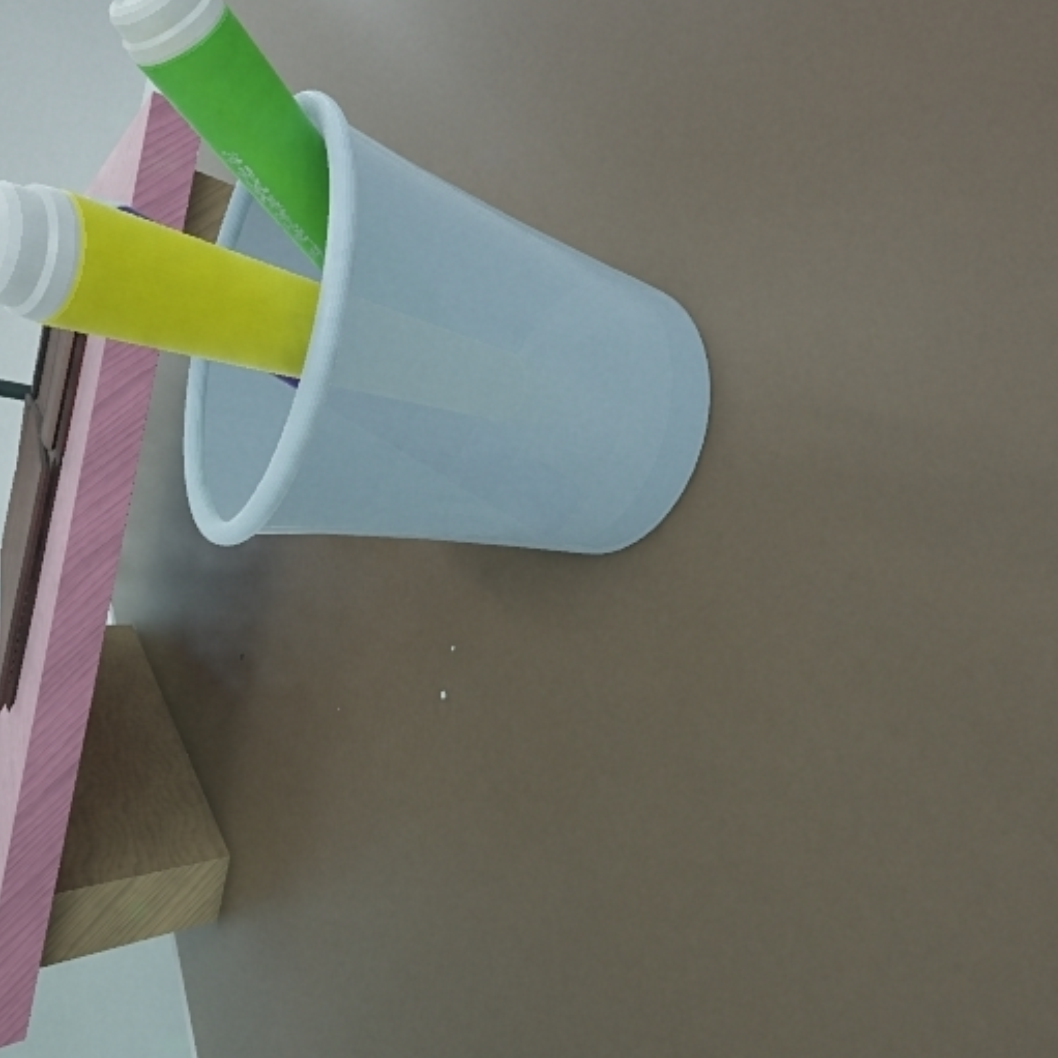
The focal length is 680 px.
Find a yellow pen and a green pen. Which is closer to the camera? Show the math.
Yellow pen: at (44, 249), depth ≈ 7.8 cm
Green pen: at (292, 179), depth ≈ 12.0 cm
Comparison: 7.8 < 12.0
Answer: yellow pen
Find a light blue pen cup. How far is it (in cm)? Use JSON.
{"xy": [549, 431], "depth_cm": 14.4}
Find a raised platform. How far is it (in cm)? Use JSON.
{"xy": [129, 789], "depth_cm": 43.2}
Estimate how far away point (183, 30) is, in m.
0.099
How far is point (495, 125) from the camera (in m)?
0.282
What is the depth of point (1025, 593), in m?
0.120
